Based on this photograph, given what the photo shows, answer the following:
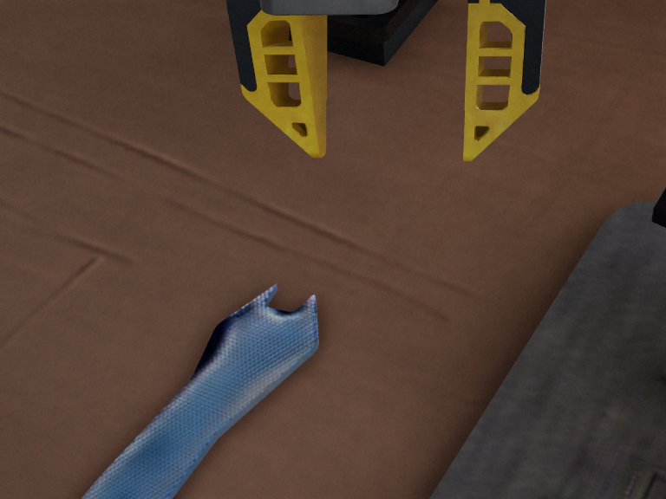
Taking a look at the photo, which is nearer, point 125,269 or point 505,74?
point 505,74

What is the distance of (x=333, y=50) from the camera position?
0.668 metres

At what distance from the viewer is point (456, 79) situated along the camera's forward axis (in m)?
0.645

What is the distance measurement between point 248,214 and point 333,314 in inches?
3.04

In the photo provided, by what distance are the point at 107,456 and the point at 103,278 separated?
100 mm

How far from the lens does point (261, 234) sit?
572 mm

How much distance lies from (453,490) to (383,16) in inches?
11.14

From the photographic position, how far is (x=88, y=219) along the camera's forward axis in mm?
587

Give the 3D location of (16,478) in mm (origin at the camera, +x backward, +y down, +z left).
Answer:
(-483, 90, 125)

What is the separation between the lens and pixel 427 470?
18.63 inches

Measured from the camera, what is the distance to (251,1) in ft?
1.381

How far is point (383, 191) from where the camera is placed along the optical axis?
58.7 centimetres

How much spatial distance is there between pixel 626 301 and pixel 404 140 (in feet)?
0.512

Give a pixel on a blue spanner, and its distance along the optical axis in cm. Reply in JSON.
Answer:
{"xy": [248, 349], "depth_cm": 51.5}

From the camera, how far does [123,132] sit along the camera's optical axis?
63.2 cm

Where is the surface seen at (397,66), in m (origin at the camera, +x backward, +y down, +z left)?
(-0.656, -0.098, -0.035)

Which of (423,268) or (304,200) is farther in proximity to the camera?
(304,200)
